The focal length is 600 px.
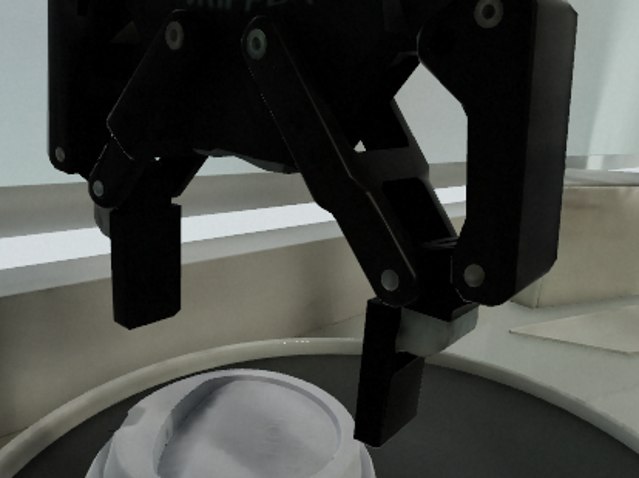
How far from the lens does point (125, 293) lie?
18.9 centimetres

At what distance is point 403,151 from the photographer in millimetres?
140

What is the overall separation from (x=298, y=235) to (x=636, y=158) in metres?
1.338

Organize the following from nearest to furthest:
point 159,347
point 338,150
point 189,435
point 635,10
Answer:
point 338,150, point 189,435, point 159,347, point 635,10

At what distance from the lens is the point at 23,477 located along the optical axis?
1.174 ft

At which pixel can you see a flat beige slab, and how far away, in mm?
(621, 335), 684 mm

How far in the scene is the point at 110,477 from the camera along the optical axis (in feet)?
0.600

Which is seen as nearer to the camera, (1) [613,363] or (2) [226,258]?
(2) [226,258]

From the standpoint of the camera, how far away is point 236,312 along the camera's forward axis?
21.79 inches

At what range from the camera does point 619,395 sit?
0.548 metres

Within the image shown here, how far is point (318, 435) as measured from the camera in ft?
0.650

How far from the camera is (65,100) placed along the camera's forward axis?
0.183 meters

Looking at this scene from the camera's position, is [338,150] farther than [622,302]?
No

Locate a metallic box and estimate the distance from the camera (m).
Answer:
(616, 179), 0.794 m

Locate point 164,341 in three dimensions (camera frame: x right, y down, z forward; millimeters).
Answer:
(-125, 84, 505)

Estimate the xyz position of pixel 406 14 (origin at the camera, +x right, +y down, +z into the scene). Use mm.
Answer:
(18, -45, 121)

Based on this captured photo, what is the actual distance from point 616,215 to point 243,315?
52.7 cm

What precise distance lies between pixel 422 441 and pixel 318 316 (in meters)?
0.242

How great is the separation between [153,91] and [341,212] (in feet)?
0.193
